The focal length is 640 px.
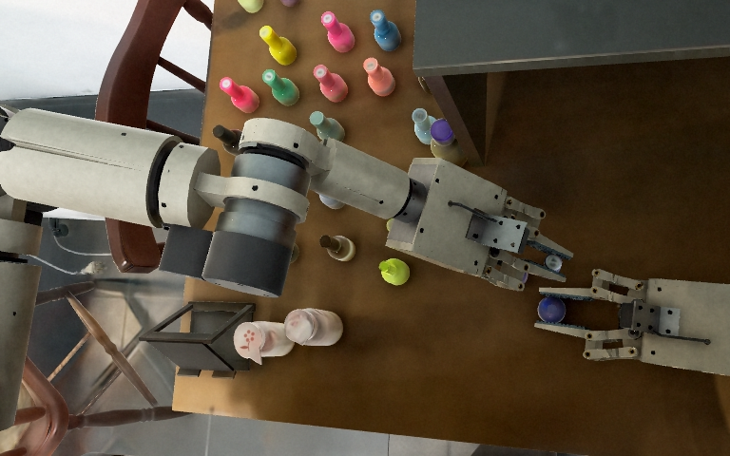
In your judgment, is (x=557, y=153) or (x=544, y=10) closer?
(x=544, y=10)

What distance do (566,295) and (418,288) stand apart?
6.82 inches

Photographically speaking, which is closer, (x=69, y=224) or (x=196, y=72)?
(x=196, y=72)

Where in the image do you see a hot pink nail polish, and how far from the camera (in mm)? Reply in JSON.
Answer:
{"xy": [339, 41], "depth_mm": 827}

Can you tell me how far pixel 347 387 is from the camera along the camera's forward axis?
30.40 inches

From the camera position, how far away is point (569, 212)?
73.6cm

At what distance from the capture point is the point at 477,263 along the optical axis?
56.0 cm

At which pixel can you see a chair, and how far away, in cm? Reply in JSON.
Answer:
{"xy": [48, 415], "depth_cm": 127.7}

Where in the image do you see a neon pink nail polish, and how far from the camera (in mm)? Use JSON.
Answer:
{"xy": [247, 100], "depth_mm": 851}

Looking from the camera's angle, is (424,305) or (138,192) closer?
(138,192)

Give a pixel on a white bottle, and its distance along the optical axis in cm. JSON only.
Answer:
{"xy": [329, 332], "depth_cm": 73.7}

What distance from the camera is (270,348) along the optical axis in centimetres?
73.6

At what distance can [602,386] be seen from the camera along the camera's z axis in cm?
69.4

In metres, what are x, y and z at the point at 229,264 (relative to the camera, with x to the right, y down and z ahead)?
(-0.090, 0.024, 0.427)

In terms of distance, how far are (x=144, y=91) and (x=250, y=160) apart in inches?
21.43

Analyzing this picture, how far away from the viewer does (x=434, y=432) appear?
73.4cm

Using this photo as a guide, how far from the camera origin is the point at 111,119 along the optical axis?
2.841 feet

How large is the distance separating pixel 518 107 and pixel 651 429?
388mm

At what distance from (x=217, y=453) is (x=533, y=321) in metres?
1.156

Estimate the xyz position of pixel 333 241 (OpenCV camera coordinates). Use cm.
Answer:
(-3.6, 1.6, 73.6)

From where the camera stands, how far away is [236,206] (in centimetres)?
44.2
